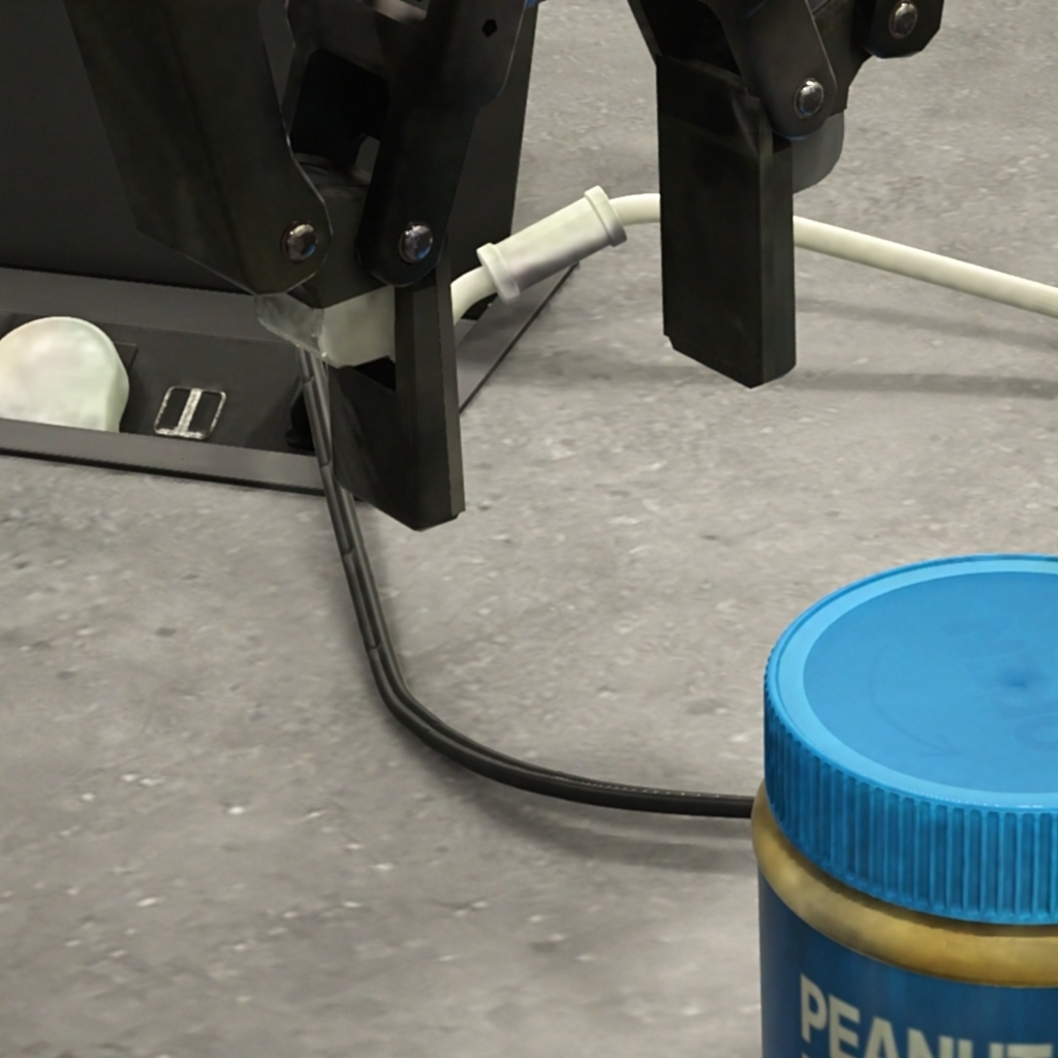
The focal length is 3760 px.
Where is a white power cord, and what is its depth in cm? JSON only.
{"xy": [521, 272], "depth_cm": 91.4}
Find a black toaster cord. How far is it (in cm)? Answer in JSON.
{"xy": [509, 771], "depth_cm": 73.7}
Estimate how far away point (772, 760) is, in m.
0.54
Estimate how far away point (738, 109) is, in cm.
52.0
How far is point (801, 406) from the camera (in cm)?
88.6
